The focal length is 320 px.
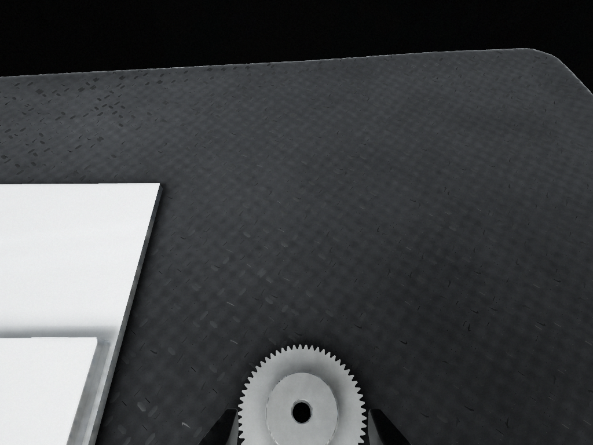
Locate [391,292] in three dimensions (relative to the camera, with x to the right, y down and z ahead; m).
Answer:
(0.059, 0.043, 0.201)

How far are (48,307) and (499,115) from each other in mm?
367

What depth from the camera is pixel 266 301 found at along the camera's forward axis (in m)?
0.199

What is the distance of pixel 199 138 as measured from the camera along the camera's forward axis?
270mm

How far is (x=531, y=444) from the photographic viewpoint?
0.525 ft

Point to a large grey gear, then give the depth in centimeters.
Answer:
(260, 401), 16.0 centimeters

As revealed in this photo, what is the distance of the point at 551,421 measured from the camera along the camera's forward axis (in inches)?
6.50

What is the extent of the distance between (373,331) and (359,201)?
3.64 inches

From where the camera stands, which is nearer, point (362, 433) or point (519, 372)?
point (362, 433)

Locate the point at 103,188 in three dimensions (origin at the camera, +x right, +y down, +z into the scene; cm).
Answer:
(-14.0, -2.5, 23.5)

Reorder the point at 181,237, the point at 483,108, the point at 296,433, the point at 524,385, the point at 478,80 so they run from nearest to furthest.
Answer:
the point at 296,433, the point at 524,385, the point at 181,237, the point at 483,108, the point at 478,80

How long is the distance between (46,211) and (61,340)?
4.12 inches

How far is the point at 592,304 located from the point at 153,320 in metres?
0.265

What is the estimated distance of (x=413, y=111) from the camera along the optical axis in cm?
28.8

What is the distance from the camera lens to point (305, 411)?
16.8cm

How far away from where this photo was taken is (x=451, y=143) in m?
0.268

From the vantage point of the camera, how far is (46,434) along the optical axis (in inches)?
5.69

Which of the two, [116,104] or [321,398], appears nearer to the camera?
[321,398]
